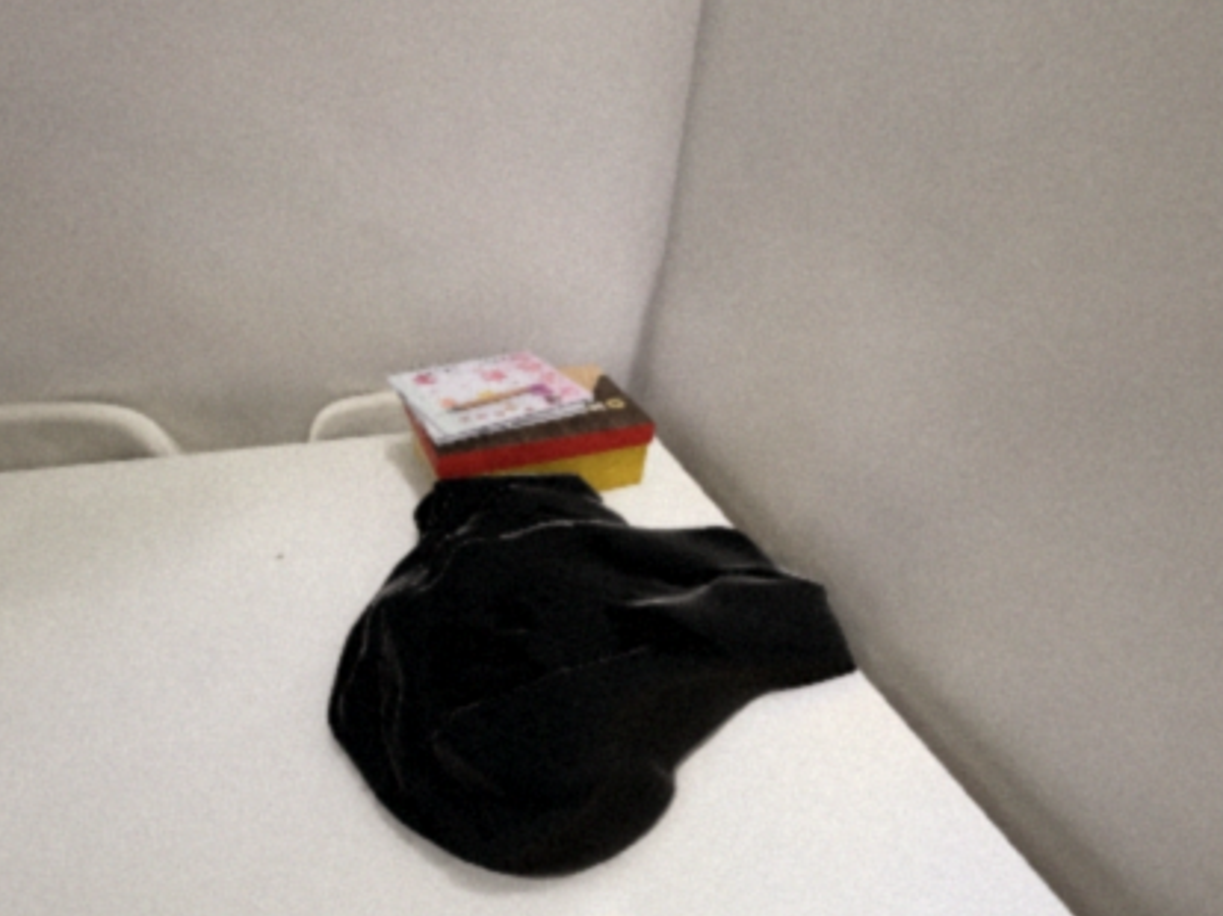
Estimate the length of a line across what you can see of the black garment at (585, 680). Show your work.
Real size: about 36.5 cm
Endpoints: (485, 868), (667, 529)
Size in pixels = sqrt((667 - 485)^2 + (868 - 529)^2) = 385 px
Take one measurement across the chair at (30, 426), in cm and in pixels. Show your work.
Real size: about 8.1 cm
Endpoints: (28, 402), (35, 469)
Size in pixels = sqrt((35 - 28)^2 + (469 - 402)^2) = 67 px
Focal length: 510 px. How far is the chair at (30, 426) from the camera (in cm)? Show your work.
Depth = focal length * real size / size in pixels = 510 * 8.1 / 67 = 61.7 cm
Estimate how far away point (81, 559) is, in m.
0.519
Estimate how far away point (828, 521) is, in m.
0.628
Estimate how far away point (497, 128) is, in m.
0.655
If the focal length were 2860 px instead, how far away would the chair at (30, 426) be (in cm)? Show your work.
Depth = focal length * real size / size in pixels = 2860 * 8.1 / 67 = 345.8 cm
